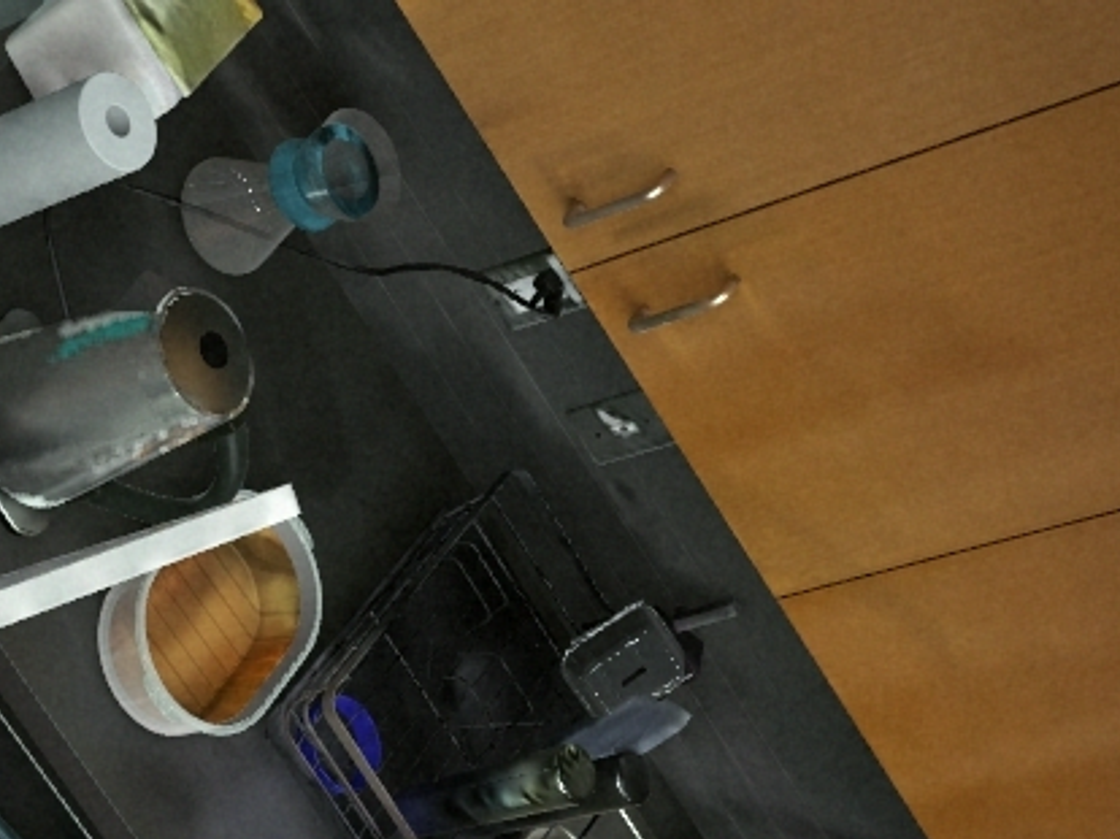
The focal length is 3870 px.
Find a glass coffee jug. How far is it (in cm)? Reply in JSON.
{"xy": [217, 204], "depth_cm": 362.0}
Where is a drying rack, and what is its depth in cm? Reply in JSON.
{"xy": [485, 688], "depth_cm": 379.8}
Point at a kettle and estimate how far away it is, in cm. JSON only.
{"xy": [52, 396], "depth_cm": 331.9}
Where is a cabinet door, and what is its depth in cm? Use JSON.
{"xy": [1067, 342], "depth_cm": 303.2}
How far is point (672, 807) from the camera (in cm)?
398.6
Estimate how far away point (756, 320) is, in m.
3.169
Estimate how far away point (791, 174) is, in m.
3.063
